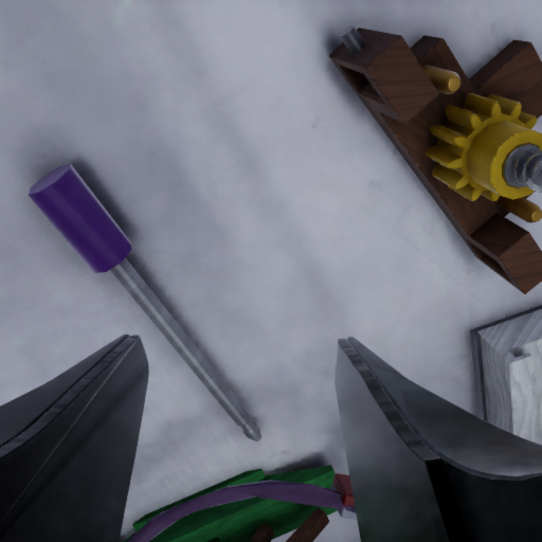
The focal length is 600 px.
<question>Measure the purple-handled rod at (x=93, y=221) to the gear at (x=461, y=148), straight line. Answer in cm.</question>
<answer>14.2</answer>
<question>distance from camera to the purple-handled rod at (x=93, y=221), in cm?</question>
<answer>22.6</answer>
<question>Depth estimate for the gear at (x=461, y=148), please. Answer in cm.</question>
<answer>22.9</answer>
